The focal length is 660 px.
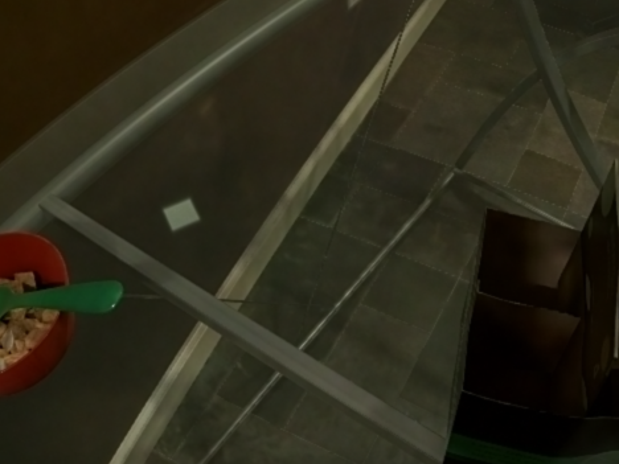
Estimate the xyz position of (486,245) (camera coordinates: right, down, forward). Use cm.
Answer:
(9.9, 0.6, 36.0)

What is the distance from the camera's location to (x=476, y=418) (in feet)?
0.94

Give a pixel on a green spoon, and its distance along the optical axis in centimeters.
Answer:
(0,300), 43.8 centimeters

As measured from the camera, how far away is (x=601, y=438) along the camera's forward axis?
27.3 cm

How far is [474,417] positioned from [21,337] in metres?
0.30

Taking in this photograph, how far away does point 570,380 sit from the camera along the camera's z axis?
29.0 centimetres

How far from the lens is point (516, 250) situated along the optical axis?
356 millimetres

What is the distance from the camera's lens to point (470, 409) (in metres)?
0.28

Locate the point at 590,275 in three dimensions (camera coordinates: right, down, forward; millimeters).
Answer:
(134, 18, 293)

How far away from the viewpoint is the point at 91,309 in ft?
1.24

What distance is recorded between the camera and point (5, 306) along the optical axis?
42.6 cm

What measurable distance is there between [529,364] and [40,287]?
0.34 meters

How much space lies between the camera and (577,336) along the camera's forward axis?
11.72 inches
